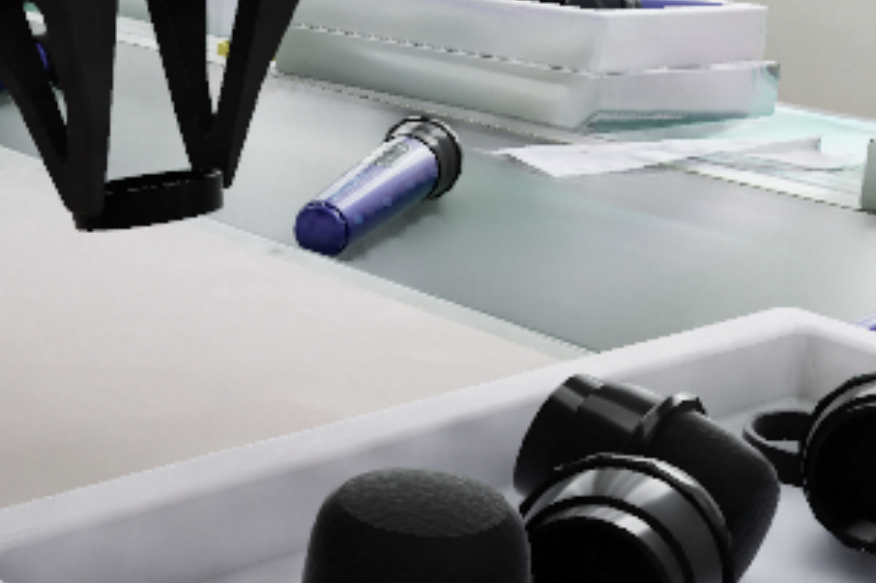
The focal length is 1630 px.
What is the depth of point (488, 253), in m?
0.877
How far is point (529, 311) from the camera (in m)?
0.771
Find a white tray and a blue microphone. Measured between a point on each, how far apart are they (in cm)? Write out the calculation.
White tray: at (720, 85), depth ≈ 135.1 cm
Blue microphone: at (404, 152), depth ≈ 92.8 cm
Gap across the image ≈ 28.8 cm
Depth gap = 135.1 - 92.8 = 42.3 cm
Distance = √(gap across the image² + depth gap²) = √(28.8² + 42.3²) = 51.2 cm
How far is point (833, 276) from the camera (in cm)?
87.1
